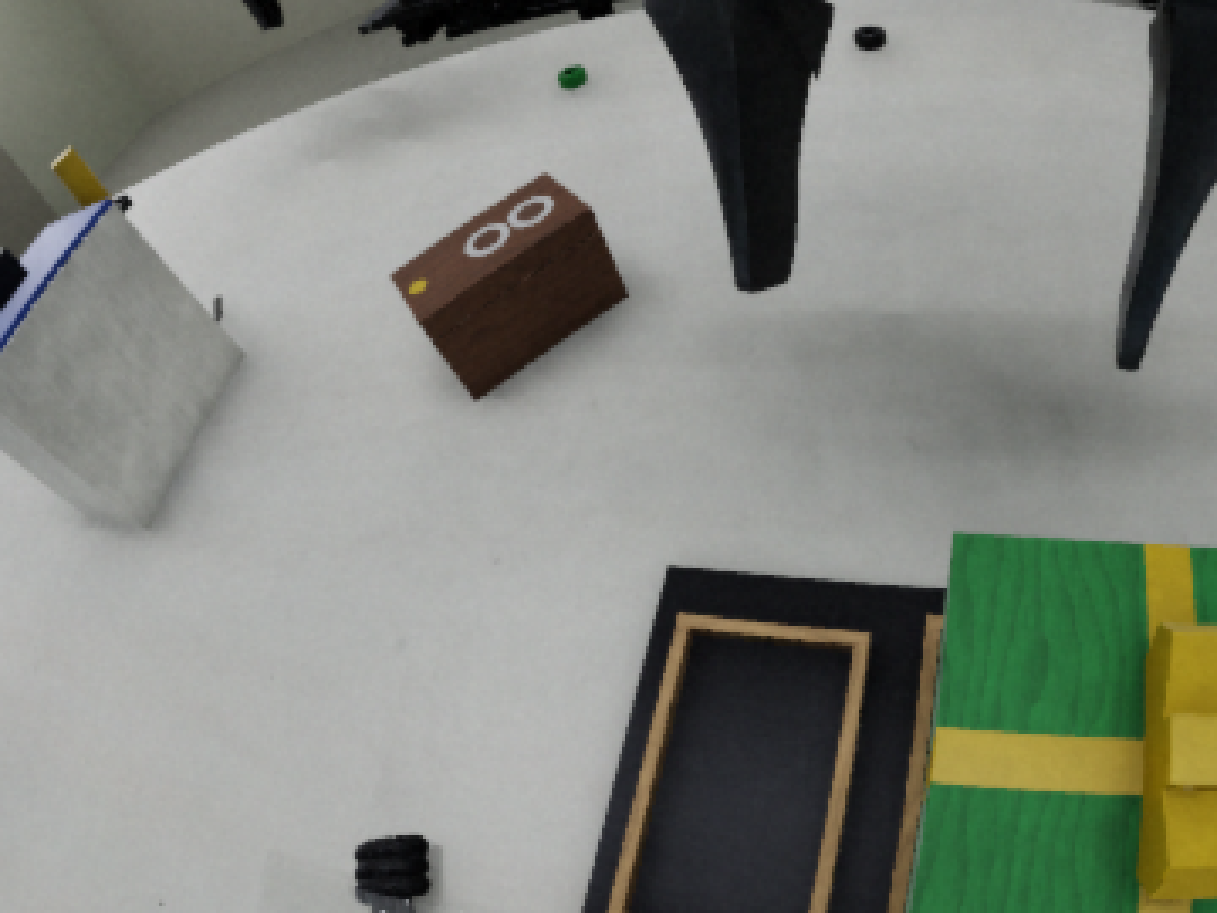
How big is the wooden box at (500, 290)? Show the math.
Physical size ≈ 7.6 cm
Endpoints: (429, 340), (597, 223)
Apparent size = √((597 − 429)² + (340 − 223)²) = 205 px
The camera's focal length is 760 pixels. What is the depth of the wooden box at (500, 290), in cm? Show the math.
Distance = focal length × physical size ÷ apparent size = 760 × 7.6 ÷ 205 = 28.2 cm
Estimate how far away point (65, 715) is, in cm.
25.9
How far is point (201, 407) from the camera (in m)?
0.33
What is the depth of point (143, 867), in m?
0.21
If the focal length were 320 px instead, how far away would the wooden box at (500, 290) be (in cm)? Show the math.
Distance = focal length × physical size ÷ apparent size = 320 × 7.6 ÷ 205 = 11.9 cm
